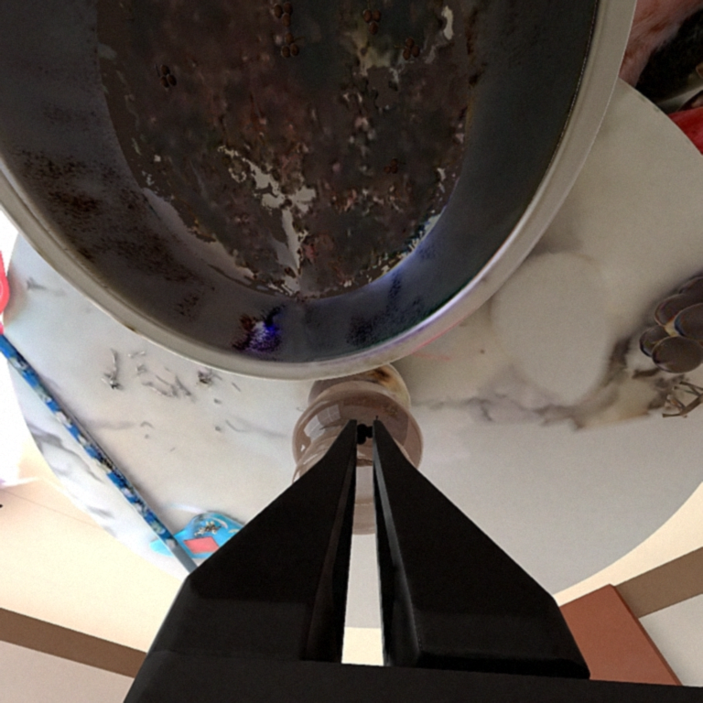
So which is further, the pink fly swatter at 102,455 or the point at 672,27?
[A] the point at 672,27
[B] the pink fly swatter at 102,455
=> A
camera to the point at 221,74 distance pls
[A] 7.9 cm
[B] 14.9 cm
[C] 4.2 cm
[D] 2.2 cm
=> B
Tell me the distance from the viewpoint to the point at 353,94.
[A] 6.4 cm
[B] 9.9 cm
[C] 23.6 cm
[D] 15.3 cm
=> D
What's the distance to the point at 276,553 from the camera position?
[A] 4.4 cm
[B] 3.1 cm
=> A
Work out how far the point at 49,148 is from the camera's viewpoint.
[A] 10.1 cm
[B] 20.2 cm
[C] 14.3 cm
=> C
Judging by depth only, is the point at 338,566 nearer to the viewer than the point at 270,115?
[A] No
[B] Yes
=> B
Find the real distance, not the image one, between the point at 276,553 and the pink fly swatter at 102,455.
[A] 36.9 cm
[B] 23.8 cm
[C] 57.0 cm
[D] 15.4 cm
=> A
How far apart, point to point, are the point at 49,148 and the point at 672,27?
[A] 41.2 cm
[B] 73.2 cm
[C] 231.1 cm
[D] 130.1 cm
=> B
